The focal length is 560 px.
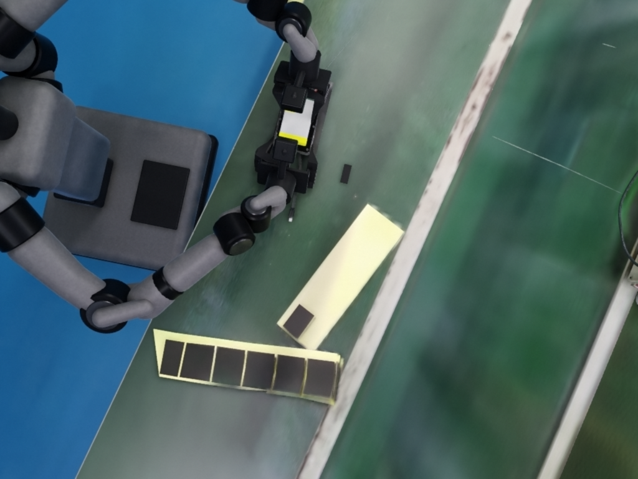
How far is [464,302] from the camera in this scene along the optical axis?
1.171 metres

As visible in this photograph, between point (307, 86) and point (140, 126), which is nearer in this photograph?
point (307, 86)

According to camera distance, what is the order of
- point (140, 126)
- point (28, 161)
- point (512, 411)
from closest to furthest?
point (28, 161)
point (512, 411)
point (140, 126)

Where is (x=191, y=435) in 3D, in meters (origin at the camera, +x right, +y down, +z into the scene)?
(-0.259, 0.398, 1.131)

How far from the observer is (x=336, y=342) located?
115.0 centimetres

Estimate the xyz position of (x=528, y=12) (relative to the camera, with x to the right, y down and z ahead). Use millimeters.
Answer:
(456, -495, 1216)

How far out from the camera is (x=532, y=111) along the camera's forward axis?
120.1 cm

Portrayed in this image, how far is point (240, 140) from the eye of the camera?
117.4 cm

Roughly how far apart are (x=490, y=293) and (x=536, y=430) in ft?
0.970

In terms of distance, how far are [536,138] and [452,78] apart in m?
0.222

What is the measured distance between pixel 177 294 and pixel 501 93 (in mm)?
796

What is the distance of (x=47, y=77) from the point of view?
42.36 inches

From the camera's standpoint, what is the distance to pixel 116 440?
112.7 centimetres

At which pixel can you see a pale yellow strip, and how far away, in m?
(280,362), 1.135 m

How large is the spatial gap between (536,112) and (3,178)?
107.8 cm

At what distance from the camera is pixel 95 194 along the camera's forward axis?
138.9 centimetres

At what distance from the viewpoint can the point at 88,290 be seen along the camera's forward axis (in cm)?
101.9

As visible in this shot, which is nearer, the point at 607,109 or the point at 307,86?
the point at 307,86
